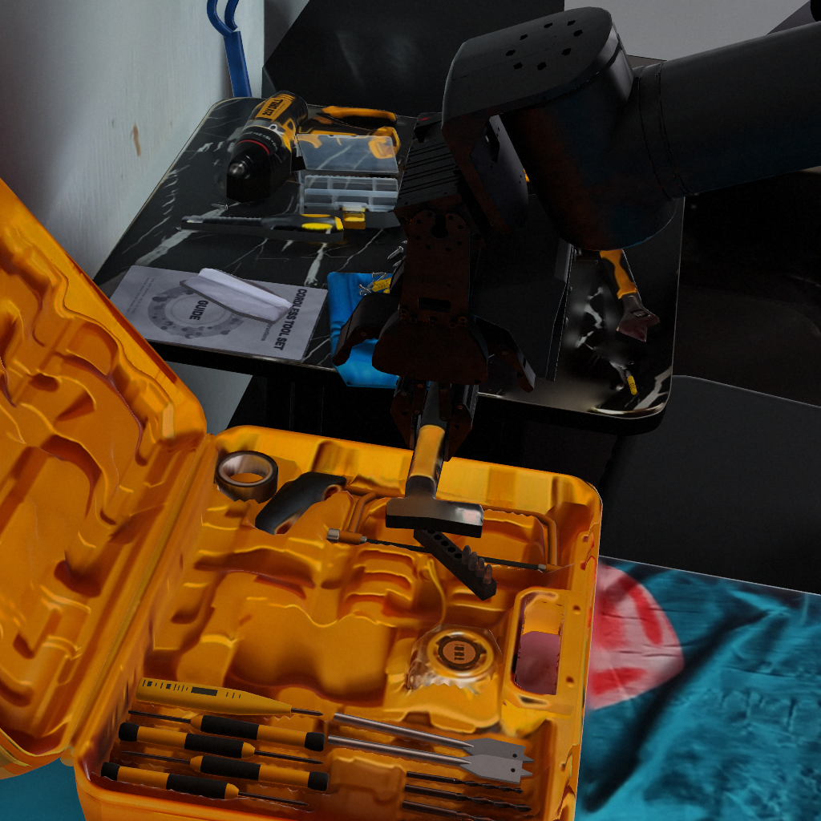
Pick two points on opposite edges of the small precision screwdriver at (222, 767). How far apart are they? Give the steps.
Physical span ≈ 12.6 cm
Opposite edges: (120, 752), (328, 783)
Span in pixels = √((328 − 120)² + (783 − 752)²) = 210 px
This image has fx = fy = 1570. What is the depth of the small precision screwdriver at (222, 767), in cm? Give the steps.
Distance from the camera = focal length × physical span / span in pixels = 1570 × 12.6 / 210 = 94.2 cm
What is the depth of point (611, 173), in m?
0.858
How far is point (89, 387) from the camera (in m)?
1.076
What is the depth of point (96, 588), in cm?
100.8
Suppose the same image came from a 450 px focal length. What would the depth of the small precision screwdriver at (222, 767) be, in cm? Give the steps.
Distance from the camera = focal length × physical span / span in pixels = 450 × 12.6 / 210 = 27.0 cm
